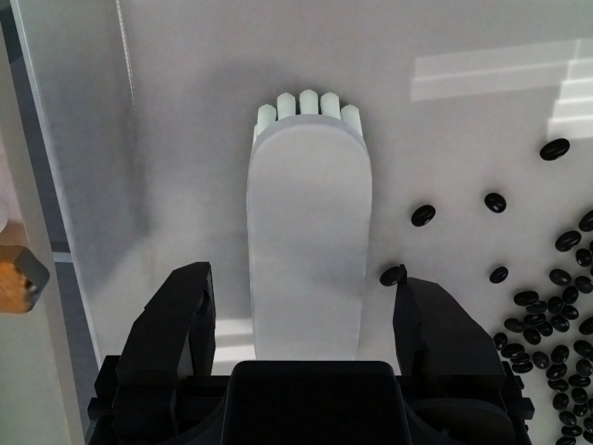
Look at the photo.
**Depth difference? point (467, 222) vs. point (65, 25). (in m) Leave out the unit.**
0.056

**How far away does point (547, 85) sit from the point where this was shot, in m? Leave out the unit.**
0.160

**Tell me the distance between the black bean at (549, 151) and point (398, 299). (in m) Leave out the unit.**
0.069

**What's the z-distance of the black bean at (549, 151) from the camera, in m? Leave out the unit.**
0.167

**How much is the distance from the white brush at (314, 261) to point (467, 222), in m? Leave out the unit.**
0.061

